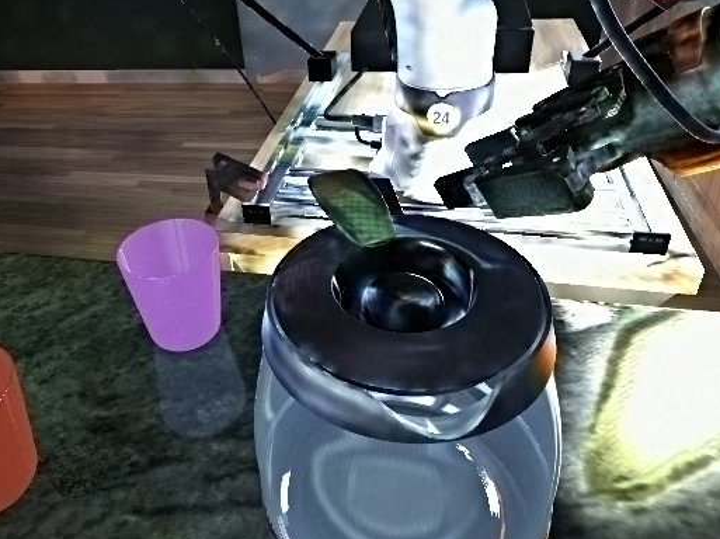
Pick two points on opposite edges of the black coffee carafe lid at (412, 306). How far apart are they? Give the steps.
Actual span ~ 11.2 cm
Edge pixels: (296, 248), (517, 359)
Span in pixels = sqrt((517 - 296)**2 + (359 - 248)**2) = 247 px
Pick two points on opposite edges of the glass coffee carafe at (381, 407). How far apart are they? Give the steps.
Actual span ~ 13.4 cm
Edge pixels: (254, 407), (559, 407)
Span in pixels = 559 - 254 = 305 px
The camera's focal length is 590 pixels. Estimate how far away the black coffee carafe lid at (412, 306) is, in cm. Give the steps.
Distance from the camera = focal length * actual span / span in pixels = 590 * 11.2 / 247 = 26.8 cm
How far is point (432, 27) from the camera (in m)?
0.633
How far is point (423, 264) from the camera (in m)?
0.288
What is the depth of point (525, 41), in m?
1.150
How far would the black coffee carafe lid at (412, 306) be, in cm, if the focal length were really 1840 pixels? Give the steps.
Distance from the camera = focal length * actual span / span in pixels = 1840 * 11.2 / 247 = 83.4 cm
